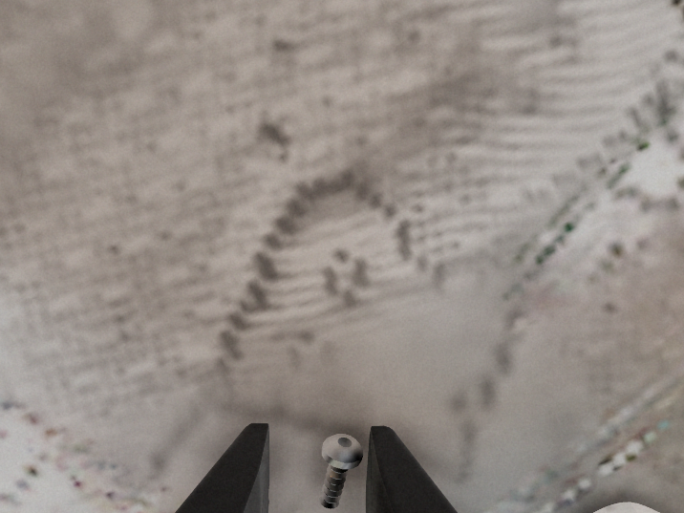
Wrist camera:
shallower of the small silver screw at [347, 457] and the surface at [222, 503]	the surface at [222, 503]
farther one between the surface at [216, 484] and the surface at [352, 454]	the surface at [352, 454]
camera depth of the surface at [205, 486]	85mm
viewer distance to the surface at [249, 439]	101mm
depth at the surface at [218, 462]	93mm
